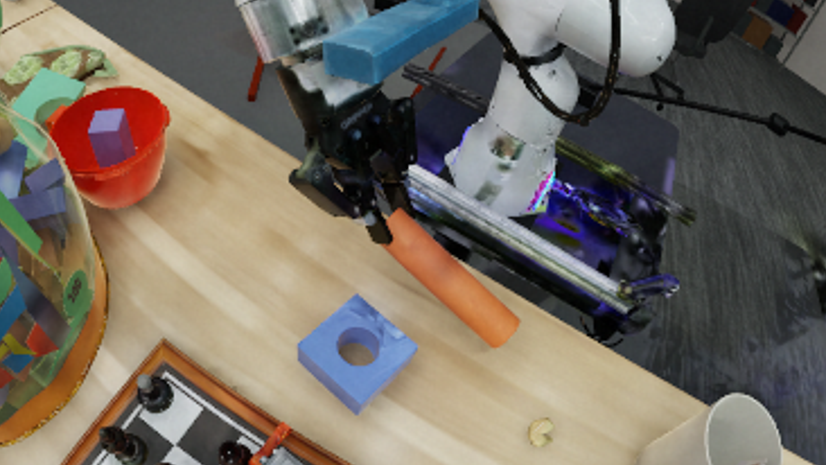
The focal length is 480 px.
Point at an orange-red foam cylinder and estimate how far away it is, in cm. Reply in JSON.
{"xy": [468, 308], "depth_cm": 40.5}
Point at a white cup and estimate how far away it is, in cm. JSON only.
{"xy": [730, 463], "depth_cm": 34.6}
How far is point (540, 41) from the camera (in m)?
0.548
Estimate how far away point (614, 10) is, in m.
0.323
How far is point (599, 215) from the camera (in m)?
0.736
